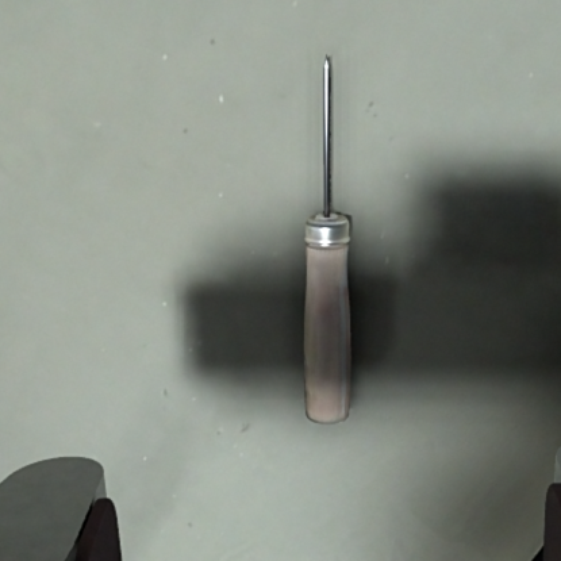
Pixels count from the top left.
camera to the awl near [323, 365] distance pls
about 306 millimeters
I'd like the distance from the camera to the spot at [89, 475].
about 169 millimeters
Would you say the spot at [326, 153] or the spot at [45, 549] is farther from the camera?
the spot at [326, 153]
How far away from the viewer does the spot at [323, 399] sit?
about 311 millimeters
What's the z-distance of the spot at [321, 284] from the camera?
about 297 millimeters
